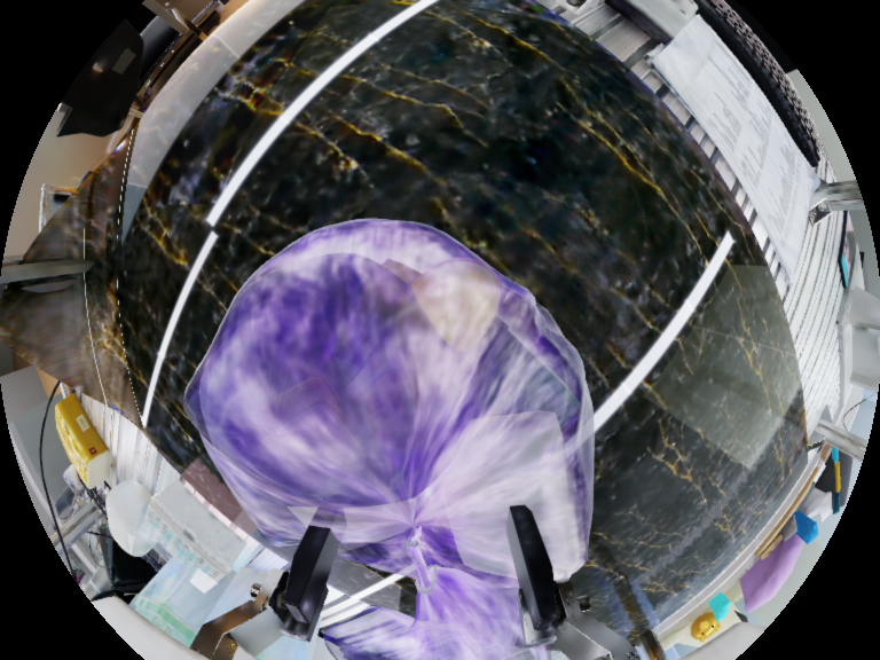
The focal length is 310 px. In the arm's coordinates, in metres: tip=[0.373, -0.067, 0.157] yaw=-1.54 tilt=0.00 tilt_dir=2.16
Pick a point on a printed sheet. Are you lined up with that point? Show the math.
Printed sheet: pixel (681, 83)
Spot straight below the gripper: (430, 420)
Error right in the picture: about 0.233 m
Error up in the picture: about 0.304 m
Picture right, in the arm's axes = (cos(yaw), sin(yaw)) = (cos(-1.54), sin(-1.54)) = (0.031, -1.000)
Picture up, in the arm's axes = (-sin(yaw), cos(yaw)) = (1.000, 0.031)
Move = error right * picture right + error up * picture up = 0.233 * (0.031, -1.000) + 0.304 * (1.000, 0.031) = (0.311, -0.224) m
New position = tip + move = (0.373, -0.067) + (0.311, -0.224) = (0.684, -0.291) m
Length of the move = sqrt(0.311^2 + (-0.224)^2) = 0.383 m
Lined up (within 0.02 m)? 0.383 >= 0.02, so no
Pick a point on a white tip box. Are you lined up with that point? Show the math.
White tip box: pixel (177, 505)
Spot straight below the gripper: (430, 420)
Error right in the picture: about -0.281 m
Error up in the picture: about -0.126 m
Picture right, in the arm's axes = (cos(yaw), sin(yaw)) = (cos(-1.54), sin(-1.54)) = (0.031, -1.000)
Picture up, in the arm's axes = (-sin(yaw), cos(yaw)) = (1.000, 0.031)
Move = error right * picture right + error up * picture up = -0.281 * (0.031, -1.000) + (-0.126) * (1.000, 0.031) = (-0.135, 0.277) m
New position = tip + move = (0.373, -0.067) + (-0.135, 0.277) = (0.238, 0.210) m
Length of the move = sqrt((-0.135)^2 + 0.277^2) = 0.308 m
Lined up (within 0.02 m)? 0.308 >= 0.02, so no
